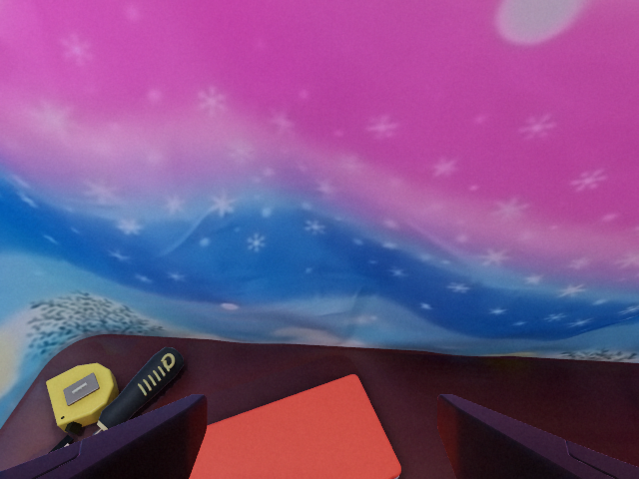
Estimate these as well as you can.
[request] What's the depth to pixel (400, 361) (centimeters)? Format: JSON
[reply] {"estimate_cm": 41.6}
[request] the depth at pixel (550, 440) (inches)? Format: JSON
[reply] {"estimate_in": 2.5}
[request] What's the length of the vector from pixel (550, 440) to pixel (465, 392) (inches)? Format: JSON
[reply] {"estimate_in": 15.0}
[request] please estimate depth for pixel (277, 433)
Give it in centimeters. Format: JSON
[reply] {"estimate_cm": 32.6}
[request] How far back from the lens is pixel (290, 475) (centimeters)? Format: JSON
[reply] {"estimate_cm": 30.1}
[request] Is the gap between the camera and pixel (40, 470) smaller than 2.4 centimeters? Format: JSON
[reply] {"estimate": false}
